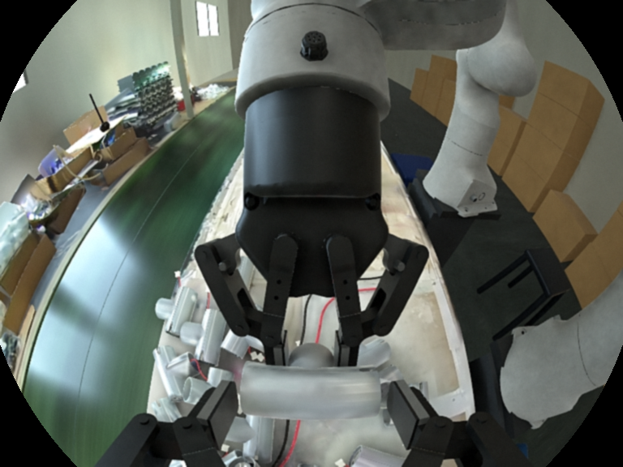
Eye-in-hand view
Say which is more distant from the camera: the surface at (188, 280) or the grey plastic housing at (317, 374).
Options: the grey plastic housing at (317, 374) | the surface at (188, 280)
the surface at (188, 280)
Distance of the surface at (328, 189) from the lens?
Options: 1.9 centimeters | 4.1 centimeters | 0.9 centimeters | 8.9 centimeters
8.9 centimeters
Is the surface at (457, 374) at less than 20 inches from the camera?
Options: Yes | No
Yes
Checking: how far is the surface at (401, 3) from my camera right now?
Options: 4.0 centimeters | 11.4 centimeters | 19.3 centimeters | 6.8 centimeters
6.8 centimeters
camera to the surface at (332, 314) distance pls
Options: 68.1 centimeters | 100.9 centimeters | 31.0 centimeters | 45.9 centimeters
31.0 centimeters
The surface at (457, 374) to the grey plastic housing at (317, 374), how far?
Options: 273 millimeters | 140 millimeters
273 millimeters
